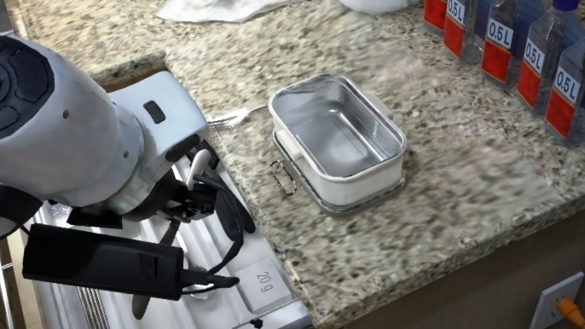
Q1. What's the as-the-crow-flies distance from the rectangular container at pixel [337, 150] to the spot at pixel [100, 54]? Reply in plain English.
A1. In the real scene, the rectangular container at pixel [337, 150] and the spot at pixel [100, 54] are separated by 468 millimeters, point to point.

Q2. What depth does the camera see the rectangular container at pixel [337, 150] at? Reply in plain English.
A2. Measured from the camera, the rectangular container at pixel [337, 150] is 858 millimeters away.

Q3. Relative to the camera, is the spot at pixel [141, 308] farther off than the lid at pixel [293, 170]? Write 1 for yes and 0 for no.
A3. 0

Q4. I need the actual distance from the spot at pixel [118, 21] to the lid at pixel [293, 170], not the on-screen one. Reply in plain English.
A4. The direct distance between the spot at pixel [118, 21] and the lid at pixel [293, 170] works out to 508 millimeters.

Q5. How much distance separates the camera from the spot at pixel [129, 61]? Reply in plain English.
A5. The range from the camera to the spot at pixel [129, 61] is 1065 millimeters.

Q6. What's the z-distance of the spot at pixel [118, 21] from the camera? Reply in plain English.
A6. The camera is separated from the spot at pixel [118, 21] by 1149 millimeters.

